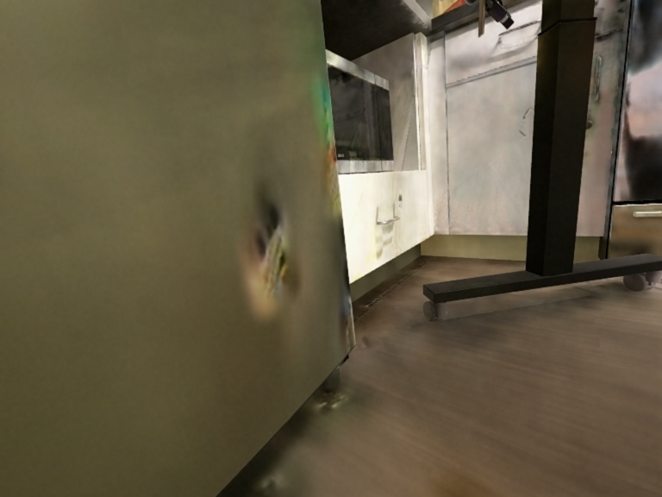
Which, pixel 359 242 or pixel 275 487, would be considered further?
pixel 359 242

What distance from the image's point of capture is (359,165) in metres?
0.864

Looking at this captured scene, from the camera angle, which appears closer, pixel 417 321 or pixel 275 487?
pixel 275 487

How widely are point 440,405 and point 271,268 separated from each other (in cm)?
34.4

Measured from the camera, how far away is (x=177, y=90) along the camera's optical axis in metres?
0.214

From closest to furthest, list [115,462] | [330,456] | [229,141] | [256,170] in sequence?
[115,462], [229,141], [256,170], [330,456]

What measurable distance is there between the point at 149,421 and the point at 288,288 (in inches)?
6.60

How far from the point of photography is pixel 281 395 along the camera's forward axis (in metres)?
0.319

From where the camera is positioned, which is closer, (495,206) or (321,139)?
(321,139)

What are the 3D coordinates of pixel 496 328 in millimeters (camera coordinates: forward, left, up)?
(613, -369, -178)

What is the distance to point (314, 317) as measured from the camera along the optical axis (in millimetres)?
368

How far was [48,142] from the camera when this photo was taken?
15.9 cm

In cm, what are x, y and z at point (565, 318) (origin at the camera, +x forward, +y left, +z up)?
(61.8, -52.7, -15.8)

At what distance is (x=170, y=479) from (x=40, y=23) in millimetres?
320

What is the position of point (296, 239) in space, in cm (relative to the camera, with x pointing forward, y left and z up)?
(33.5, 4.2, 1.1)

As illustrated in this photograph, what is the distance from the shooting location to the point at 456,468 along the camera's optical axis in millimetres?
330

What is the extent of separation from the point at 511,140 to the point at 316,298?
90.4 cm

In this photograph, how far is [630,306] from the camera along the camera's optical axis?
0.635 metres

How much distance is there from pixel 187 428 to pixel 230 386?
0.147ft

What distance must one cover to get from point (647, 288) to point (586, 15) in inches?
25.35

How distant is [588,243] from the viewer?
907 millimetres

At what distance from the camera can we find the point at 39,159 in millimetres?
156

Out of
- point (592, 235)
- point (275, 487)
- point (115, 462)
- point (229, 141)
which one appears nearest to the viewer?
point (115, 462)
